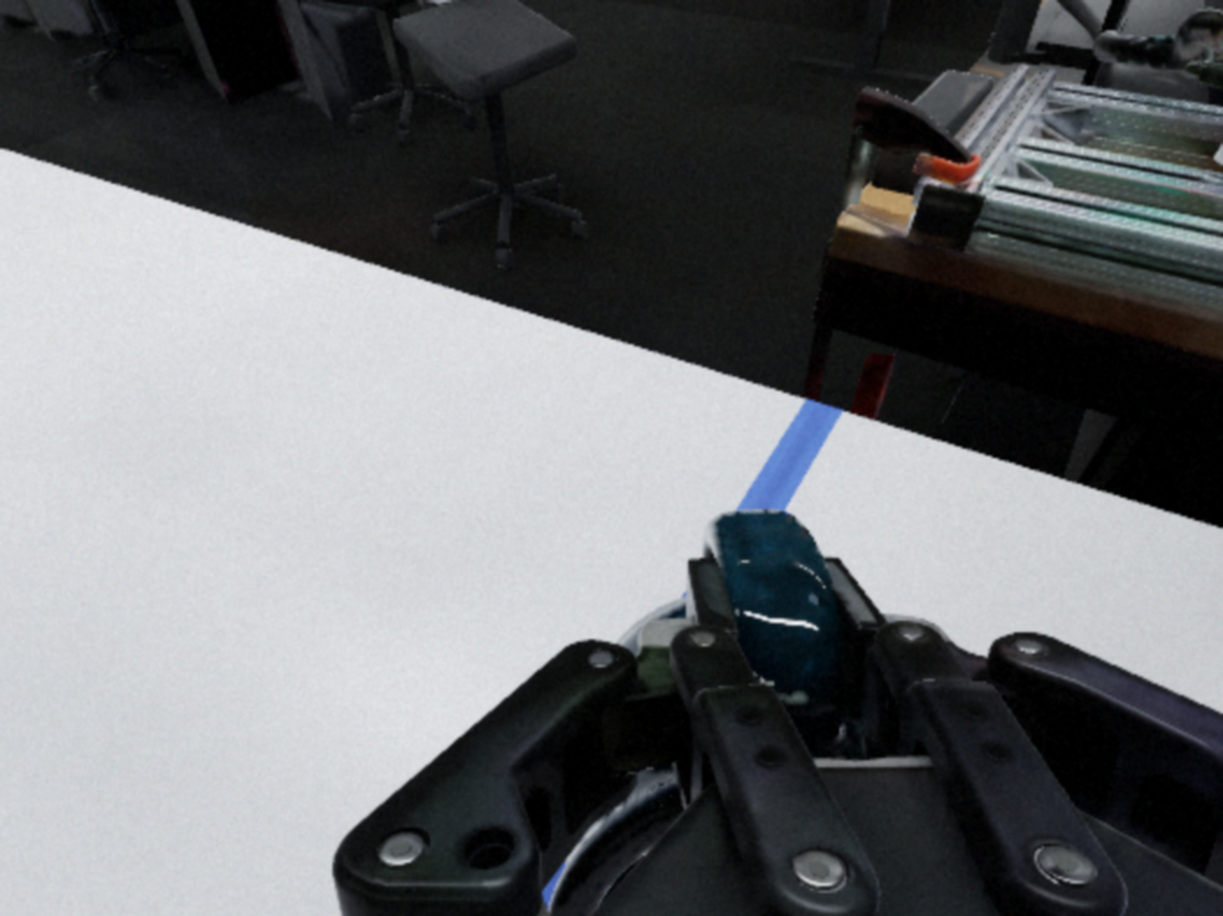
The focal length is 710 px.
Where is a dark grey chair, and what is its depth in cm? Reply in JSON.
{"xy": [519, 45], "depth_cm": 169.2}
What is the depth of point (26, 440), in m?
0.43
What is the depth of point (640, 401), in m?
0.45
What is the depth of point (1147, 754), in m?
0.10
